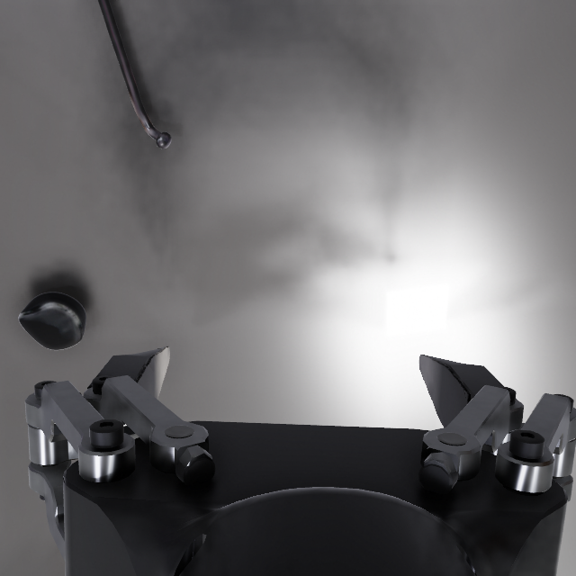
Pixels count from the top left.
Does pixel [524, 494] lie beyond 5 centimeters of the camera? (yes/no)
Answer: yes
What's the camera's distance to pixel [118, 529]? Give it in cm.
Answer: 10.6 centimeters
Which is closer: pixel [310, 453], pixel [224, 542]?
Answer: pixel [224, 542]
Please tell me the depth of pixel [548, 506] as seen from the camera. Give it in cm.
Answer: 11.4 centimeters
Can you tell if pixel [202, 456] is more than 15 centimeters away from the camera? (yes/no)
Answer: no
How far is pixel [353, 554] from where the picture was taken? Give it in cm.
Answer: 7.7 centimeters
